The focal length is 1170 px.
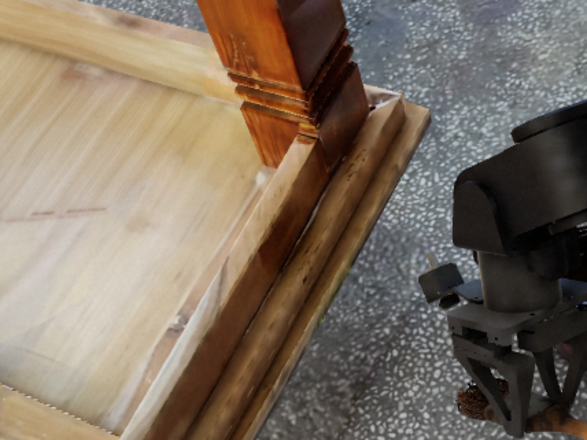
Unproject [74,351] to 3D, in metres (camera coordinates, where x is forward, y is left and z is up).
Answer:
(0.928, 0.175, -0.105)

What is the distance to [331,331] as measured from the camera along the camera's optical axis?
1343 millimetres

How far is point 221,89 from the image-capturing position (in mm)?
1035

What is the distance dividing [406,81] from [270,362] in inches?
28.76

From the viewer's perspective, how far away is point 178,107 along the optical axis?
105.6 cm

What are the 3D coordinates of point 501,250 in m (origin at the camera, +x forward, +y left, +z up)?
(0.818, -0.145, -0.021)

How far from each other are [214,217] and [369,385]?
0.39 meters

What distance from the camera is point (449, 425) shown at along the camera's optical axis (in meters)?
1.24

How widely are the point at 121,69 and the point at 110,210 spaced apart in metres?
0.16

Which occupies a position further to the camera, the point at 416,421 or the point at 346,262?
the point at 416,421

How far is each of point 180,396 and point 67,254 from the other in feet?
0.72

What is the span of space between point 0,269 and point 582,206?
49.3 cm

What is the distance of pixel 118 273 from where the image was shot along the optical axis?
3.162 feet

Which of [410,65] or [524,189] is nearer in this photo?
[524,189]

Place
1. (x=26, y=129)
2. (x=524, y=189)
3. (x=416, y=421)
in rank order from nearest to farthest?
(x=524, y=189)
(x=26, y=129)
(x=416, y=421)

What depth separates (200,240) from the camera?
38.07 inches

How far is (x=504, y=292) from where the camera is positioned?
843 mm

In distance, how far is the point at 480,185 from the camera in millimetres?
820

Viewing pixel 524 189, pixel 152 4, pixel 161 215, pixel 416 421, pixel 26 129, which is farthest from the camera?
pixel 152 4

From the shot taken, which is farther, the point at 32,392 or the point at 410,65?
the point at 410,65

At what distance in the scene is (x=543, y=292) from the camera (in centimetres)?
84.0

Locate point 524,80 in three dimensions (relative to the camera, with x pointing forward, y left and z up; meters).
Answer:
(1.493, -0.293, 0.178)

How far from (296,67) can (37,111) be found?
34.1cm
